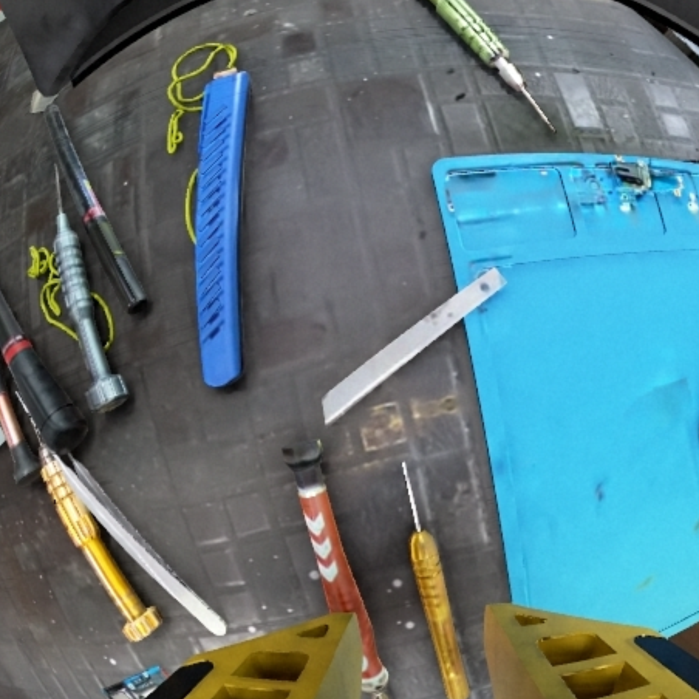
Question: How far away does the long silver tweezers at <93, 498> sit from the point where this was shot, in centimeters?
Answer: Estimated at 14.9 centimeters.

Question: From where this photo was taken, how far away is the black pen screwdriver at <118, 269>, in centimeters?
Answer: 15.1 centimeters or so.

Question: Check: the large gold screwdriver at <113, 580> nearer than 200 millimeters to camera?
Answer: Yes.

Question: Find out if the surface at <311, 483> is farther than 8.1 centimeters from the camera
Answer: Yes.

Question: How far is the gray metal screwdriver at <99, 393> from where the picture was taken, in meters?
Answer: Around 0.143 meters.

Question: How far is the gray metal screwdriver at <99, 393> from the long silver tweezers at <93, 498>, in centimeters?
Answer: Roughly 4.6 centimeters.

